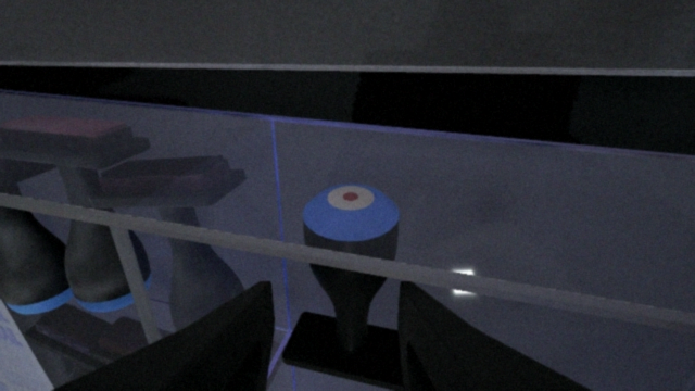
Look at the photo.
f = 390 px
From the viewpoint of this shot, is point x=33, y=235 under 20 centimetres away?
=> yes
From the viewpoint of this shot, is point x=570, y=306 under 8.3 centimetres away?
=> yes
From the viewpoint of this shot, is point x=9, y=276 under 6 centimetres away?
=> no
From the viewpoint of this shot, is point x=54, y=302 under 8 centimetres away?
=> no
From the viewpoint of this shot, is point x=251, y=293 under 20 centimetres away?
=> yes
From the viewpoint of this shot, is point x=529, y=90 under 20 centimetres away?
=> yes
